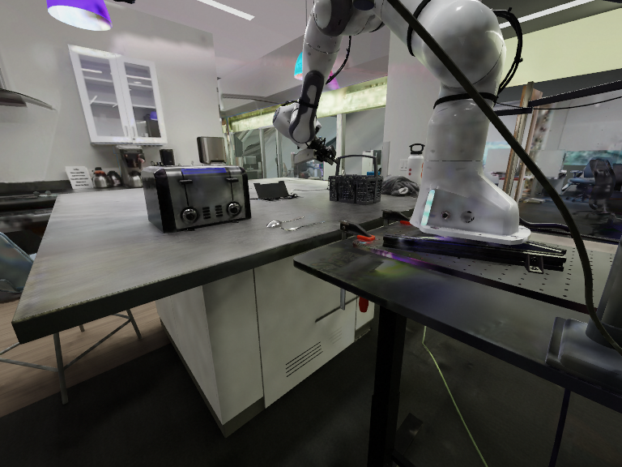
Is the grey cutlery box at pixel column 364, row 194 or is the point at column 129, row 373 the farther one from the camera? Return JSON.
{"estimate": "point at column 129, row 373"}
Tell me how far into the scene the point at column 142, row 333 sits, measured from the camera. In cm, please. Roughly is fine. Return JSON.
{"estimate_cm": 179}
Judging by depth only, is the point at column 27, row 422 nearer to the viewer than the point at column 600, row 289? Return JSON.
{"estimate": false}
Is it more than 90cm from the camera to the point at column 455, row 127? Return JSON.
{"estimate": false}
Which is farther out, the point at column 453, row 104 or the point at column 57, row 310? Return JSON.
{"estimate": "point at column 453, row 104"}
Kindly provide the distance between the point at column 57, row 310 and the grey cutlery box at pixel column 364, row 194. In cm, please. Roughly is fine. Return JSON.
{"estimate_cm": 101}
